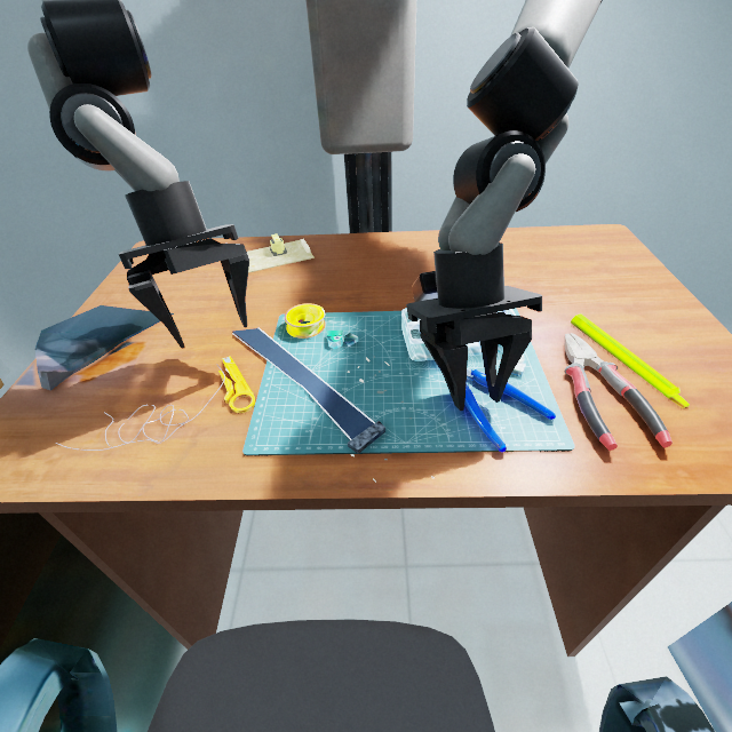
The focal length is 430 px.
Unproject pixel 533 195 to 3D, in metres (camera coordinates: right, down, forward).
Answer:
(0.130, -0.133, 0.337)

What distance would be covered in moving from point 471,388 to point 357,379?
4.74 inches

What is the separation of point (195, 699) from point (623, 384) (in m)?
0.601

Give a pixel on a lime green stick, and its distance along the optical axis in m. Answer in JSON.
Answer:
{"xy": [589, 328], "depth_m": 0.503}

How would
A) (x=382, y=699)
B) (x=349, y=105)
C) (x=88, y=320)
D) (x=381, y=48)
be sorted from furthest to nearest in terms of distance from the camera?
(x=349, y=105)
(x=381, y=48)
(x=88, y=320)
(x=382, y=699)

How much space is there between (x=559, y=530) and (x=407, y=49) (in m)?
0.943

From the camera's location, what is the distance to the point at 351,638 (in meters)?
0.555

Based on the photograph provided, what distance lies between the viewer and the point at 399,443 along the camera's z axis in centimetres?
40.0

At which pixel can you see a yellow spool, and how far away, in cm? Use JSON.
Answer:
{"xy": [318, 325], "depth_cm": 52.2}

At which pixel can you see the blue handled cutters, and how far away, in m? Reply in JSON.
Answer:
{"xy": [490, 431], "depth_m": 0.393}

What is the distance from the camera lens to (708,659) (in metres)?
0.794

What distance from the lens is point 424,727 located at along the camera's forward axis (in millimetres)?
487

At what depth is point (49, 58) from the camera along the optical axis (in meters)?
0.329

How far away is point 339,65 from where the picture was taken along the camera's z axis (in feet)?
2.300

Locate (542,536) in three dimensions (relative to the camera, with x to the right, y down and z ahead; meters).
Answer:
(0.413, 0.400, 1.012)

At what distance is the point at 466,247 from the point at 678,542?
49.8 cm

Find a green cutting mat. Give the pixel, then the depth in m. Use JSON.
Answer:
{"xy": [421, 434], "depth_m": 0.407}

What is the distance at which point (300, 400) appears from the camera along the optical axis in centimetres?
44.5

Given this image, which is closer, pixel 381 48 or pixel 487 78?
pixel 487 78

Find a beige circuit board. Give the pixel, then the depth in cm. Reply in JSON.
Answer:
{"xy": [284, 255], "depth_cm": 67.7}

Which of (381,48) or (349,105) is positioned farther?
(349,105)

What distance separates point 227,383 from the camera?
464mm

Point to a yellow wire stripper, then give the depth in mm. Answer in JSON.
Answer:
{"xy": [233, 370], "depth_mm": 483}
